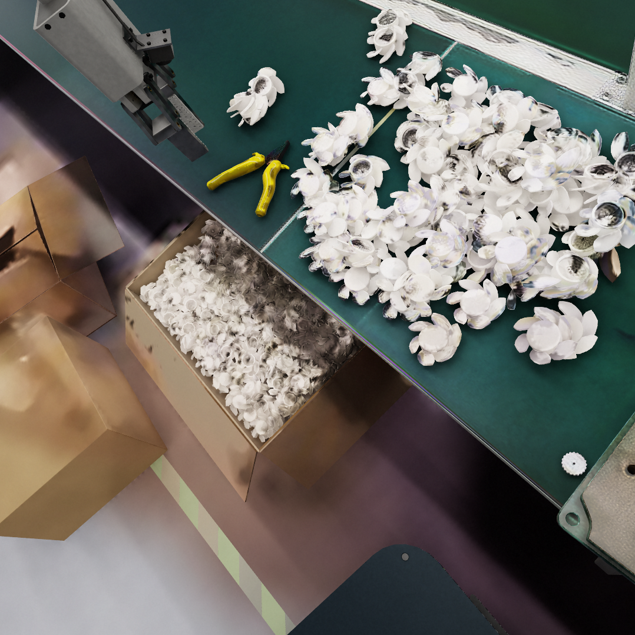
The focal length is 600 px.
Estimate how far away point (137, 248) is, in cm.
178.1
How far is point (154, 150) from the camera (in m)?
0.83
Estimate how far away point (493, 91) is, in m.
0.66
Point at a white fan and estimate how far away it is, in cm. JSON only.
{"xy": [465, 134], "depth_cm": 61.3}
